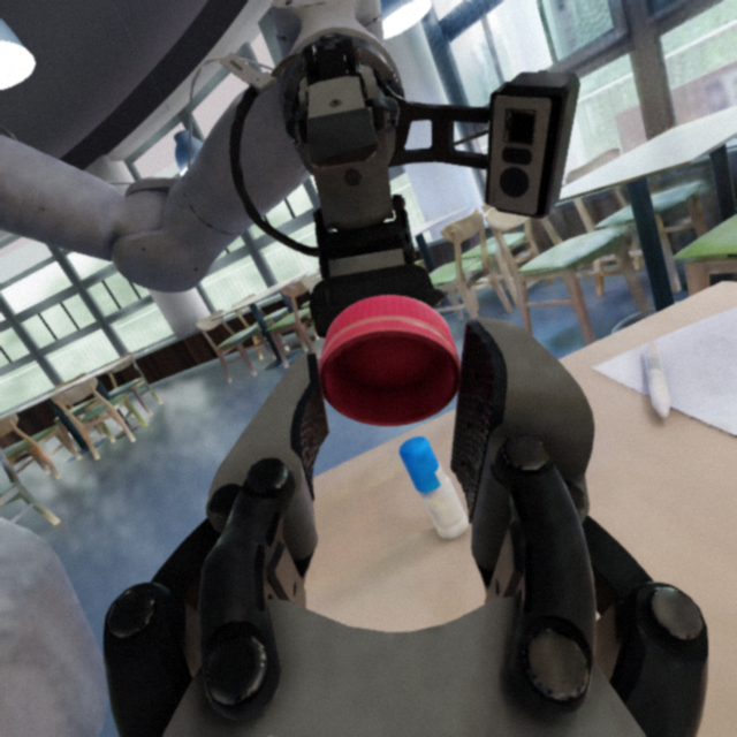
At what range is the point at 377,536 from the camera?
1.261ft

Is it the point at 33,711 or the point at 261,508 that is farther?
the point at 33,711

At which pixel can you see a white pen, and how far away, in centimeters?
(662, 401), 36.4 centimeters

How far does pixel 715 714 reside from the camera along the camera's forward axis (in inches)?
7.38

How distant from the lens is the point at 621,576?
8.2 cm

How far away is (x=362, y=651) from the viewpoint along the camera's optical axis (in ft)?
0.214

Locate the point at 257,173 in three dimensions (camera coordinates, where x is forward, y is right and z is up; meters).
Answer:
(0.369, -0.093, 0.163)

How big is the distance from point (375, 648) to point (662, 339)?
1.704ft

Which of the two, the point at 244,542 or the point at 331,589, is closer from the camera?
the point at 244,542

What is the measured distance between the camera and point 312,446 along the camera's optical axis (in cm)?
11.9

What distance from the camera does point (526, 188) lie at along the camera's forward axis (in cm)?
24.3

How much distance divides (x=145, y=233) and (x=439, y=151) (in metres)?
0.355

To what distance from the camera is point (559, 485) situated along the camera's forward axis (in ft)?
0.245

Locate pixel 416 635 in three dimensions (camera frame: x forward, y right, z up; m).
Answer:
(0.066, 0.007, -0.040)

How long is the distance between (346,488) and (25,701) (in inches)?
11.29

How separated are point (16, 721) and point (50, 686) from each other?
0.097 ft

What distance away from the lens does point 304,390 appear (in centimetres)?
11.3

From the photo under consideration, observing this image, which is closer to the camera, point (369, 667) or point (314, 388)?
point (369, 667)
